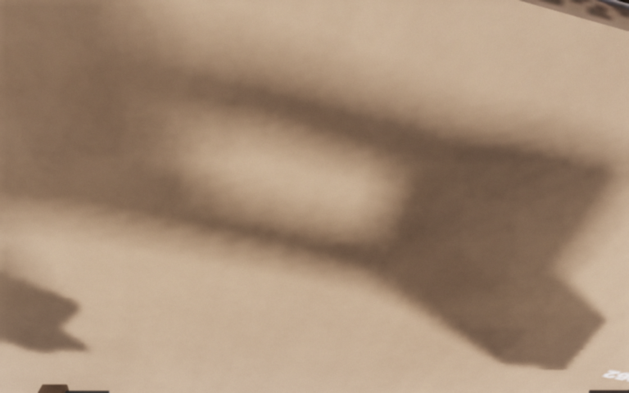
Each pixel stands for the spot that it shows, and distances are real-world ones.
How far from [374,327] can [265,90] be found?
0.058 metres

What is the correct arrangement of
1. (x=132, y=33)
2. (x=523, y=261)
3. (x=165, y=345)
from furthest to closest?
(x=165, y=345), (x=523, y=261), (x=132, y=33)

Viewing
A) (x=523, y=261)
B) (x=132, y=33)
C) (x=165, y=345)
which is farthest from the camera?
(x=165, y=345)

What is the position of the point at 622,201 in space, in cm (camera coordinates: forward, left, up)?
(9.4, -4.6, -0.1)

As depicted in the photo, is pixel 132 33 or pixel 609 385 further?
pixel 609 385

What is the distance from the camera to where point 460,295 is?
0.112m

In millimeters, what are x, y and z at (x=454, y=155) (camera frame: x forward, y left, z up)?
(88, -20, 6)

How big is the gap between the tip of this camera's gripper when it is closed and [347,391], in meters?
0.014

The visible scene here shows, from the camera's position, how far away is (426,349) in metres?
0.125

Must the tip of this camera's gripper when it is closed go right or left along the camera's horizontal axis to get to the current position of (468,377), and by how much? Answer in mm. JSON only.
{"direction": "right", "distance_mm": 26}

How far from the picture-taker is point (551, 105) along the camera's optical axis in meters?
0.082

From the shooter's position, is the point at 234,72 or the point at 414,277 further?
the point at 414,277

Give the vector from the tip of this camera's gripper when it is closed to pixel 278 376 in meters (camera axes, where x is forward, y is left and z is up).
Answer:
(0.006, 0.014, -0.005)

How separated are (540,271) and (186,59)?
0.222 ft

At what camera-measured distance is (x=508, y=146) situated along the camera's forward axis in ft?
0.285

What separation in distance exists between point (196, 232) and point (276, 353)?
0.039 metres

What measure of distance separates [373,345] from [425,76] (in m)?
0.064

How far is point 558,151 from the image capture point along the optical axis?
87 millimetres

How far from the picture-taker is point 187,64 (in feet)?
0.259

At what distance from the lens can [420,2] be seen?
72mm

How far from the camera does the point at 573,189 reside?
0.092 meters

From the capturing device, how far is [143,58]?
0.258ft

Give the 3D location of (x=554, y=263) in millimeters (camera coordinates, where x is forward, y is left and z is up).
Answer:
(105, -40, -11)

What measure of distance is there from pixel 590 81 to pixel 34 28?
6.9 cm

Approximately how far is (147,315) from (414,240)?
0.053 metres

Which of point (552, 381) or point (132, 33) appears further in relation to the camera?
point (552, 381)
